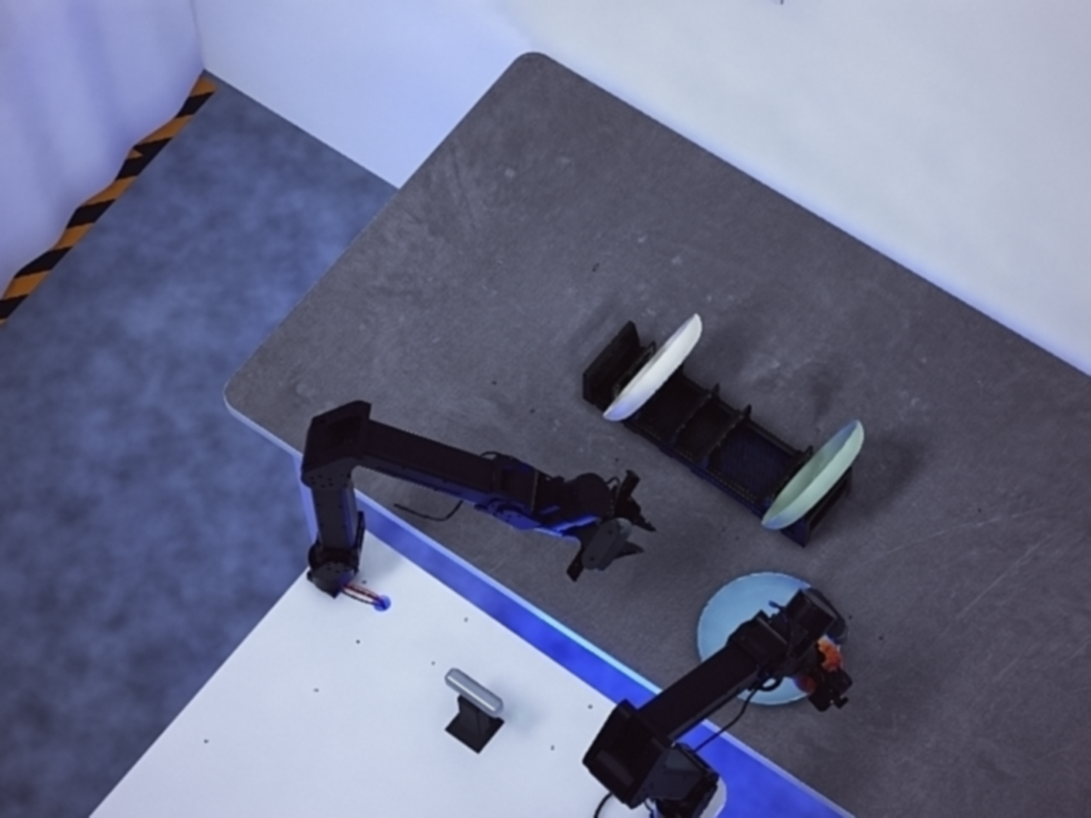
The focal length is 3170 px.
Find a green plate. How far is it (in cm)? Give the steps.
Position in the image: (845, 443)
Edges: (767, 526), (863, 430)
Apparent span = sqrt((863 - 767)^2 + (526 - 430)^2) = 136 px
Physical span ≈ 18.9 cm
Depth = focal length * physical span / apparent span = 3170 * 18.9 / 136 = 440.5 cm
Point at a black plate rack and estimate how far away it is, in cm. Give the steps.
Position in the image: (725, 433)
Edges: (692, 472), (735, 409)
Apparent span = sqrt((735 - 692)^2 + (472 - 409)^2) = 76 px
Physical span ≈ 11.5 cm
Depth = focal length * physical span / apparent span = 3170 * 11.5 / 76 = 479.7 cm
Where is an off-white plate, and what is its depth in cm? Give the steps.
Position in the image: (668, 357)
Edges: (612, 420), (701, 322)
Apparent span = sqrt((701 - 612)^2 + (420 - 322)^2) = 132 px
Physical span ≈ 18.7 cm
Depth = focal length * physical span / apparent span = 3170 * 18.7 / 132 = 449.1 cm
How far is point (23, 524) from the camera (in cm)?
540.7
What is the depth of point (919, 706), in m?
4.381
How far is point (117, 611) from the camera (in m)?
5.325
